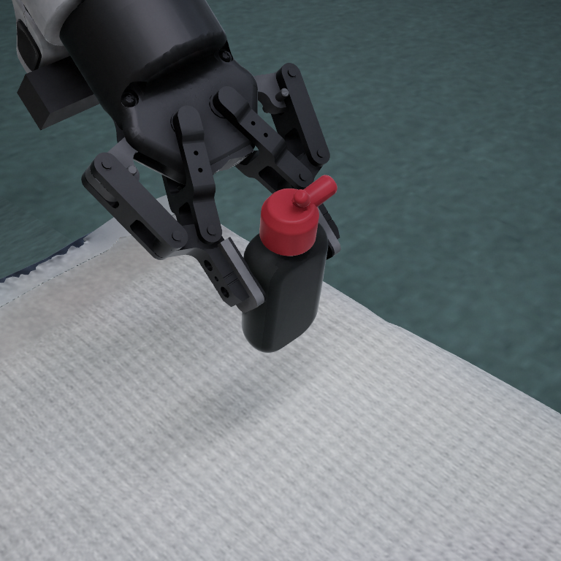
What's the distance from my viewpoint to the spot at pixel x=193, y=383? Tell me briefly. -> Estimated at 0.583 m.
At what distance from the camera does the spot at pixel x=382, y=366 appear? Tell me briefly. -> Looks like 0.603 m.
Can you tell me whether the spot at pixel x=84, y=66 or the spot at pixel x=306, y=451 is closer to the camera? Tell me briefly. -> The spot at pixel x=84, y=66.
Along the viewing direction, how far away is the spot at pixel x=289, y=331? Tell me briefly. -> About 0.479 m.
